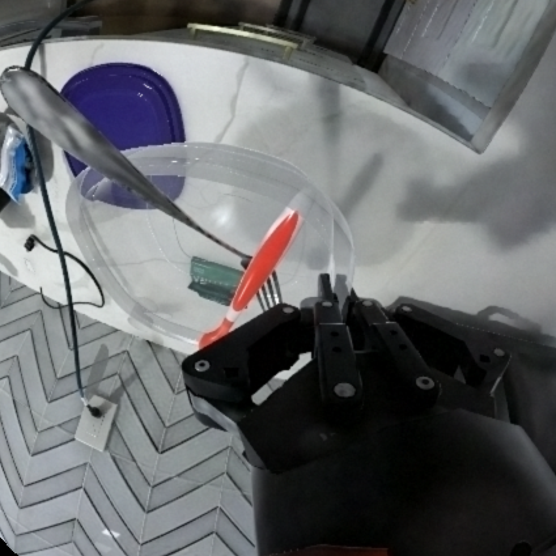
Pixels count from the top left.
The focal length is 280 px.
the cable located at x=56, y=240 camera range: 296 millimeters
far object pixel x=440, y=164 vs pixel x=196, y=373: Pixel x=440, y=164
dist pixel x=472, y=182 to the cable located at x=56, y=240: 499 millimeters
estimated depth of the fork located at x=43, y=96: 51 millimeters
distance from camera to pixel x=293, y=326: 116 millimeters
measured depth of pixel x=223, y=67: 179 millimeters
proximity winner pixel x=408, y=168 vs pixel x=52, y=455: Pixel x=408, y=168
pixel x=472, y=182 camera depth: 215 millimeters
